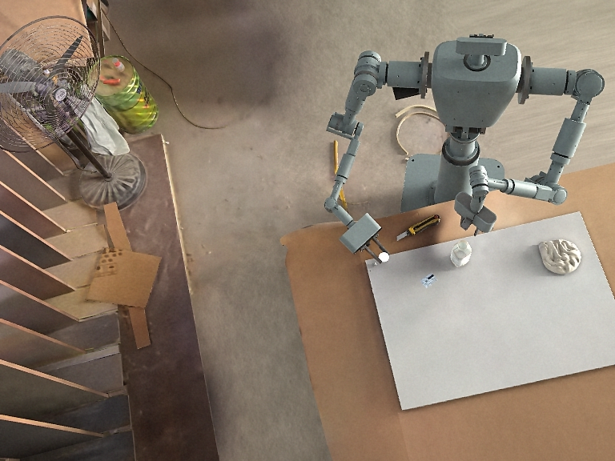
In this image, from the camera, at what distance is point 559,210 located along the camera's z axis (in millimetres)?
2651

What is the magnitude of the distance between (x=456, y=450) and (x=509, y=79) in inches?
52.99

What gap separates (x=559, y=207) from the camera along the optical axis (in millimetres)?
2656

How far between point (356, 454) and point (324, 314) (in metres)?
0.565

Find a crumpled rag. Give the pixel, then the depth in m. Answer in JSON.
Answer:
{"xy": [564, 262], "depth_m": 2.512}

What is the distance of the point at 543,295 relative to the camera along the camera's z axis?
2513mm

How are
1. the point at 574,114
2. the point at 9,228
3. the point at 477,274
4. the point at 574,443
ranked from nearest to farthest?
the point at 574,114
the point at 574,443
the point at 477,274
the point at 9,228

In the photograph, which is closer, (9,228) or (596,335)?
(596,335)

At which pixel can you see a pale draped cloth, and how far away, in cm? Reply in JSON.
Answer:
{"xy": [110, 144], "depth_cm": 373.8}

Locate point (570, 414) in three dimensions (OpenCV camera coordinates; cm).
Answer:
(97.1, 68.2, 235.6)

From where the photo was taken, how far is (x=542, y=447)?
2328 millimetres

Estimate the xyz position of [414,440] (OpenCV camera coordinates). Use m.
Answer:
(0.402, 0.790, 2.396)

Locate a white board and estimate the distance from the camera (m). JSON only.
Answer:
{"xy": [488, 299], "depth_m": 2.536}

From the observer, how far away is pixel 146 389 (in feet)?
11.193

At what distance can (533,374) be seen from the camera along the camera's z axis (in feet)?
7.904

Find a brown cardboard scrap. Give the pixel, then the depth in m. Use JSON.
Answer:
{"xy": [131, 271], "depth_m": 3.655}

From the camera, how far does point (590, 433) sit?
7.624 feet

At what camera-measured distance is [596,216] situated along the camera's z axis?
262.1 cm

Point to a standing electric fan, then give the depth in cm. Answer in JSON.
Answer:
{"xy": [129, 179], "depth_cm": 383.9}

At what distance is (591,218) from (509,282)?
444 mm

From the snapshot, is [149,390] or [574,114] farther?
[149,390]

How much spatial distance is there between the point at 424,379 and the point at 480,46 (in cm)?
124.0
